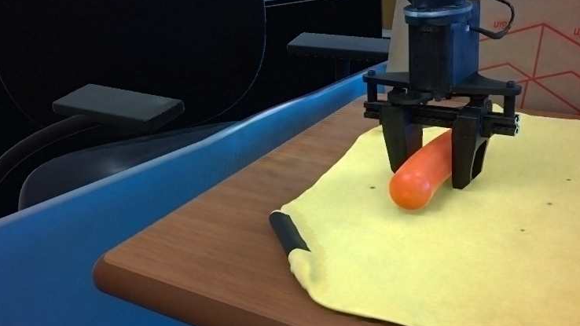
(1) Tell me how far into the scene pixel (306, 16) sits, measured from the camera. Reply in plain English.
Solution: I'd say 1.58 m.
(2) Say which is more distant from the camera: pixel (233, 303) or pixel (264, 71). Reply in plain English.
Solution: Pixel (264, 71) is more distant.
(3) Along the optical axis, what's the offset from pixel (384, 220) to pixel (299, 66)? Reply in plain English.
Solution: Pixel (299, 66) is farther by 1.22 m.
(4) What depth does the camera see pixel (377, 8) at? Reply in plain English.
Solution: It's roughly 1.64 m from the lens.
